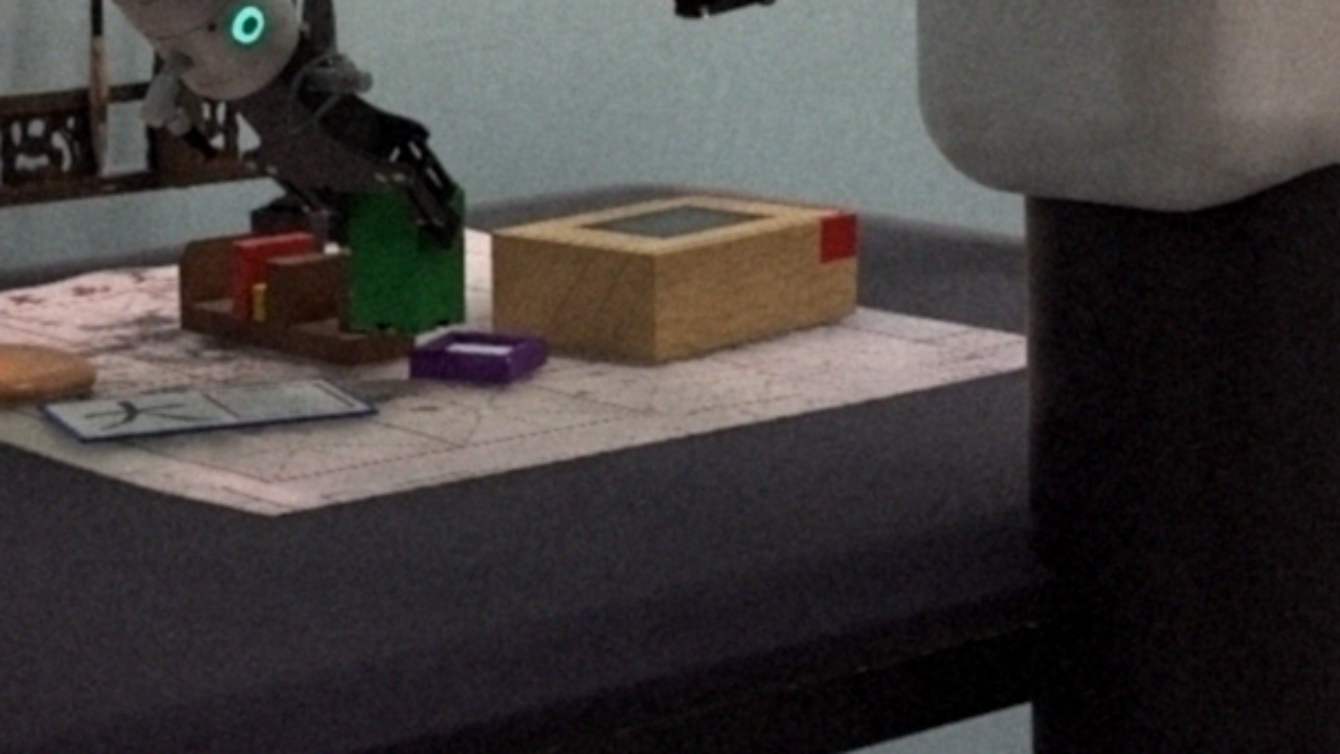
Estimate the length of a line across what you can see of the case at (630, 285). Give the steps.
Physical size ≈ 18.7 cm
Opposite edges: (492, 312), (856, 242)
Apparent size = √((856 − 492)² + (312 − 242)²) = 371 px
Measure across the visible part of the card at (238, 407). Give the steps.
Physical size ≈ 13.7 cm
Opposite edges: (57, 424), (357, 396)
Apparent size = √((357 − 57)² + (424 − 396)²) = 301 px
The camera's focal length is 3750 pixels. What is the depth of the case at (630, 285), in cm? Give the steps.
Depth = focal length × physical size / apparent size = 3750 × 18.7 / 371 = 189.0 cm
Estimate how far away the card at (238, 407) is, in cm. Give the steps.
Depth = focal length × physical size / apparent size = 3750 × 13.7 / 301 = 170.7 cm
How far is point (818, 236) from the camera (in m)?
1.837
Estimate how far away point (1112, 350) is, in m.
1.377
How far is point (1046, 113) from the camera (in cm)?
134.6
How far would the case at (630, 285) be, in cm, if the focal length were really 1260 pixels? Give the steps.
Depth = focal length × physical size / apparent size = 1260 × 18.7 / 371 = 63.5 cm
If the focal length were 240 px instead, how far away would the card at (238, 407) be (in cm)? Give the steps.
Depth = focal length × physical size / apparent size = 240 × 13.7 / 301 = 10.9 cm
